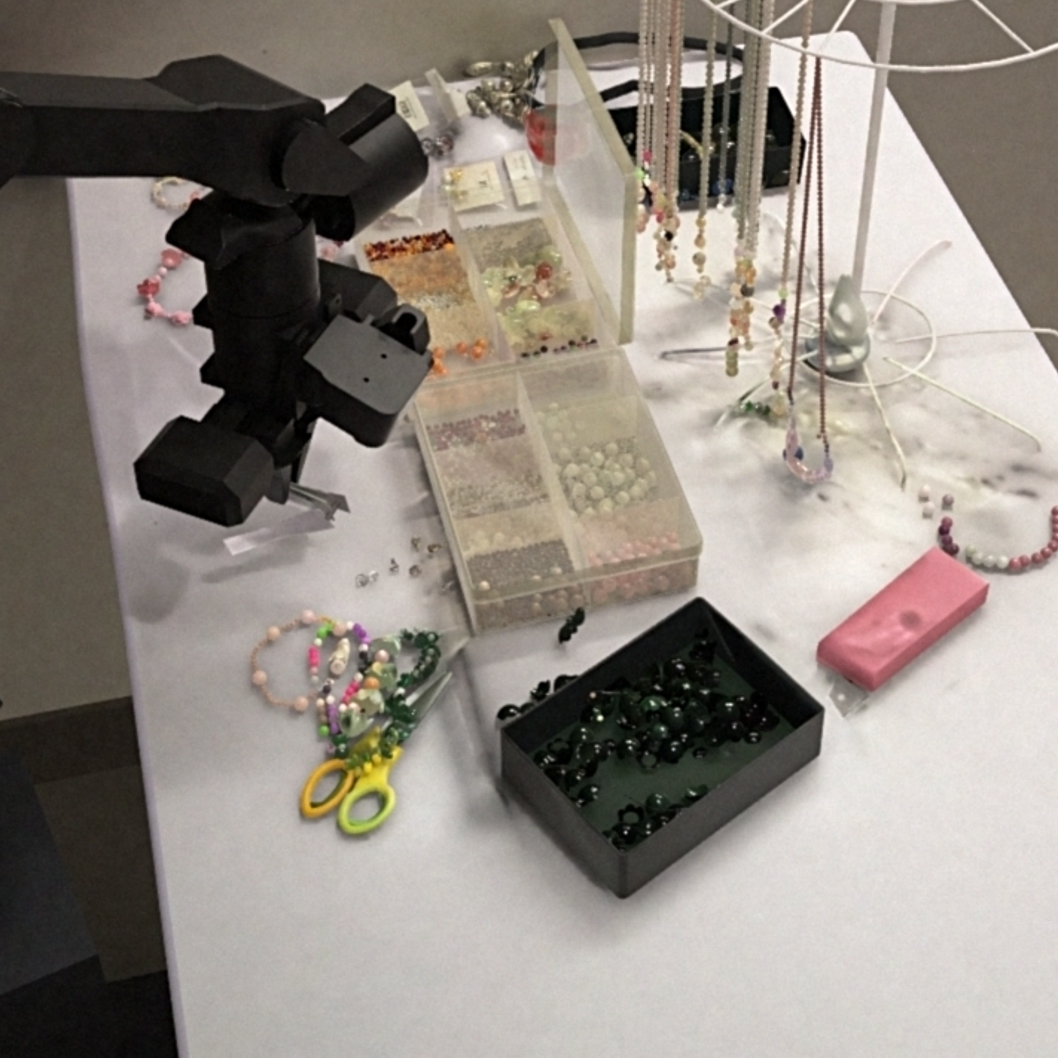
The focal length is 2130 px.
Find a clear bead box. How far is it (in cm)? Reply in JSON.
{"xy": [514, 502], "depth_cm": 121.8}
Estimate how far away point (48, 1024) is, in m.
1.061
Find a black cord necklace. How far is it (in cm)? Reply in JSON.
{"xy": [523, 106], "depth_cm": 154.3}
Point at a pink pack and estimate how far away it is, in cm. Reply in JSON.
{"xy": [915, 610], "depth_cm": 119.8}
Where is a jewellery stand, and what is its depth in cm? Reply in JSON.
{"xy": [844, 331], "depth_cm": 134.8}
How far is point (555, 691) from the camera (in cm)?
112.3
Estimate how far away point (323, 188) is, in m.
1.042
